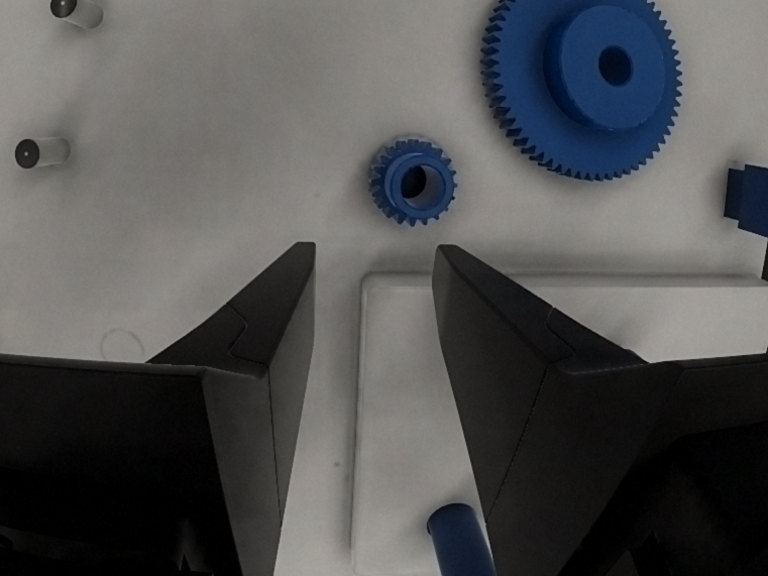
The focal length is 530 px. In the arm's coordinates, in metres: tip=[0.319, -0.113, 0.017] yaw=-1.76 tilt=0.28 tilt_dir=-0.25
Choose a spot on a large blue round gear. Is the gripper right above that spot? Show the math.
Large blue round gear: at (555, 94)
Where the gripper would land: (362, 236)
Gap right in the picture ≈ 0.048 m
Gap up in the picture ≈ 0.042 m
Picture right, in the arm's axes = (cos(yaw), sin(yaw)) = (cos(-1.76), sin(-1.76)) = (-0.188, -0.982)
Picture up, in the arm's axes = (-sin(yaw), cos(yaw)) = (0.982, -0.188)
Move = gap right * picture right + gap up * picture up = 0.048 * (-0.188, -0.982) + 0.042 * (0.982, -0.188) = (0.032, -0.055) m
Goal = tip + move = (0.319, -0.113) + (0.032, -0.055) = (0.351, -0.168) m
Length of the move = sqrt(0.032^2 + (-0.055)^2) = 0.064 m
Lined up (within 0.02 m)? 0.064 >= 0.02, so no
